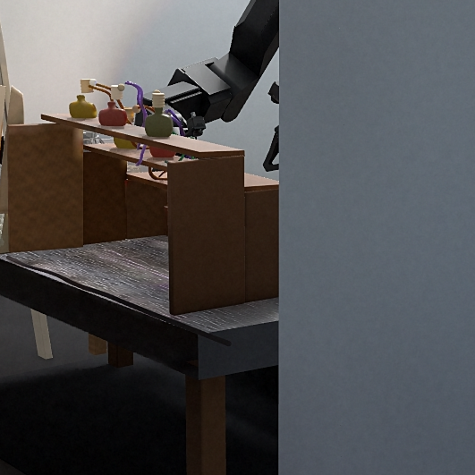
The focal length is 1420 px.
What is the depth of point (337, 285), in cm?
156.2
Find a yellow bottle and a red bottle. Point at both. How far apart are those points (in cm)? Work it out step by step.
Yellow bottle: pixel (82, 112), depth ≈ 219.4 cm
Red bottle: pixel (121, 120), depth ≈ 210.9 cm
Offset across the image ≈ 6.9 cm
Depth offset = 219.4 − 210.9 = 8.5 cm
Straight-line distance = √(offset across the image² + depth offset²) = √(6.9² + 8.5²) = 10.9 cm
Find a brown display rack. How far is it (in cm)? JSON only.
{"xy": [51, 179], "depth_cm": 225.7}
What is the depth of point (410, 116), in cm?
143.5
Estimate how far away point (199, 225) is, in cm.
188.6
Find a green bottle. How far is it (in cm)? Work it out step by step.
Position in the image: (164, 128)
Opposite edges: (159, 90), (159, 136)
Size in pixels = 136 − 90 = 46 px
Actual size ≈ 6.7 cm
Distance = focal length × actual size / size in pixels = 1420 × 6.7 / 46 = 206.8 cm
